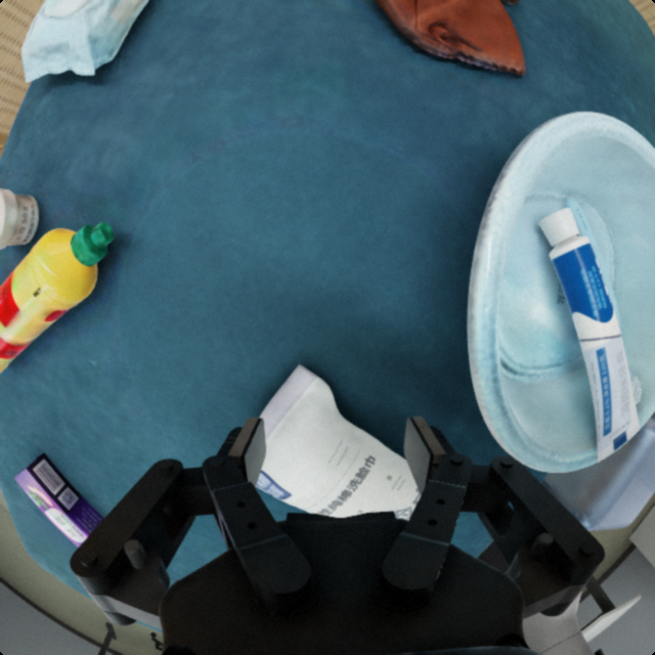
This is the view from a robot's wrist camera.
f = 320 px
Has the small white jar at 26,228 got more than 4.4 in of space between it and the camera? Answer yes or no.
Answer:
Yes
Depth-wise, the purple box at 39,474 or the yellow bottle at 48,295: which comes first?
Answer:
The yellow bottle, I think.
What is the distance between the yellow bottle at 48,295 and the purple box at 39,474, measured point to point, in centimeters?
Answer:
Around 24.6 cm, point to point.
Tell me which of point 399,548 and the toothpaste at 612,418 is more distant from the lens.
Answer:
The toothpaste at 612,418 is more distant.
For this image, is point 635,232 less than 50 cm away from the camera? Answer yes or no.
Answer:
Yes
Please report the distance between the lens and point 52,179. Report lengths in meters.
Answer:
I'd say 0.189 m.
